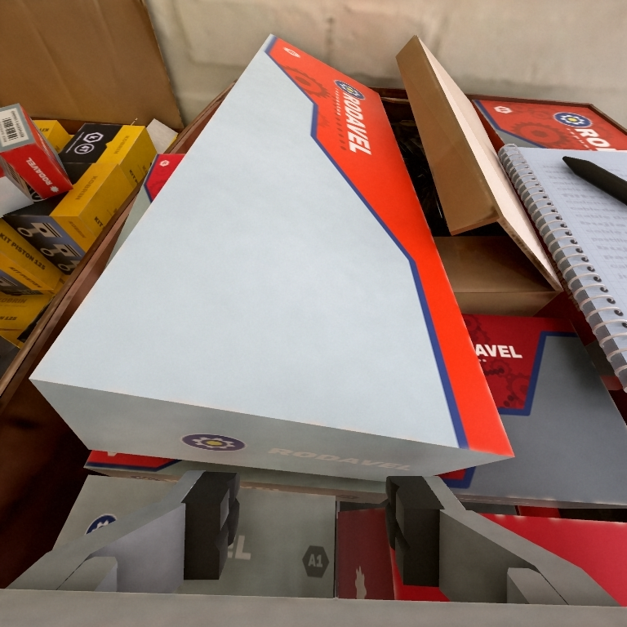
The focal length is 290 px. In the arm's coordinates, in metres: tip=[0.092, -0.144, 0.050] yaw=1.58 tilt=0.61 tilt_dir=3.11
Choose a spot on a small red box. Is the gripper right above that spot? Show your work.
Small red box: at (46, 173)
Going straight down, the gripper lands at: (309, 502)
Error right in the image ≈ -0.209 m
Error up in the image ≈ 0.206 m
Image right, in the arm's axes = (cos(yaw), sin(yaw)) = (cos(1.58), sin(1.58)) = (-0.009, 1.000)
Image up, in the arm's axes = (-sin(yaw), cos(yaw)) = (-1.000, -0.009)
Move = error right · image right + error up · image up = -0.209 · (-0.009, 1.000) + 0.206 · (-1.000, -0.009) = (-0.204, -0.211) m
Goal = tip + move = (0.092, -0.144) + (-0.204, -0.211) = (-0.112, -0.355) m
Distance to move = √((-0.204)² + (-0.211)²) = 0.293 m
Lined up (within 0.02 m)? 0.293 ≥ 0.02, so no
